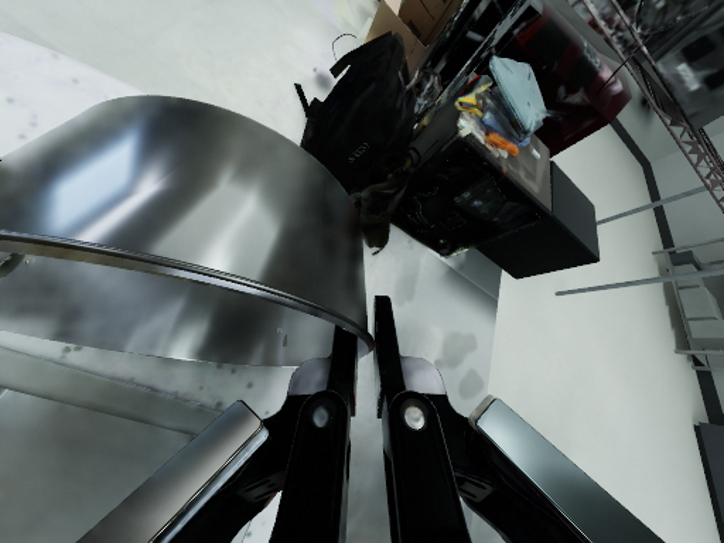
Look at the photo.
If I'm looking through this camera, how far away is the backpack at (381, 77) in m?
approximately 0.539 meters
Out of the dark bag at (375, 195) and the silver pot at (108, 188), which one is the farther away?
the dark bag
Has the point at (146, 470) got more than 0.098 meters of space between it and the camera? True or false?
true
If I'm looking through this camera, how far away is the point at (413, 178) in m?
approximately 0.741 meters
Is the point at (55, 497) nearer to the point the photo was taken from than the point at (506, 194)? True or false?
true
